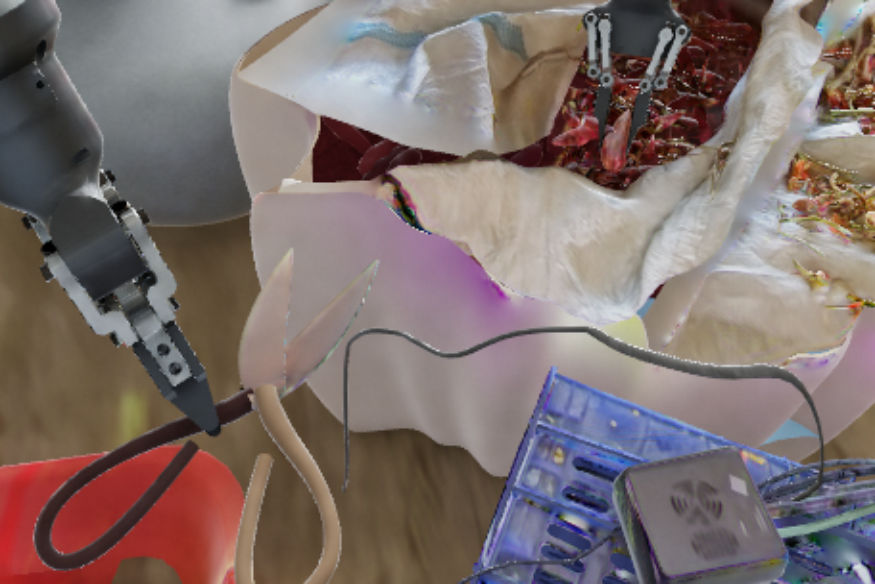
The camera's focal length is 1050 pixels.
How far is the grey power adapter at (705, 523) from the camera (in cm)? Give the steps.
Actual size: about 8.5 cm
Edges: (625, 541), (767, 510)
Size in pixels = sqrt((767 - 625)^2 + (541 - 510)^2) = 145 px
Distance from the camera = focal length * actual size / size in pixels = 1050 * 8.5 / 145 = 61.6 cm
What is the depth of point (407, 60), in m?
0.93
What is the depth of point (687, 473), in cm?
63.1
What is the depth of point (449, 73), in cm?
92.0
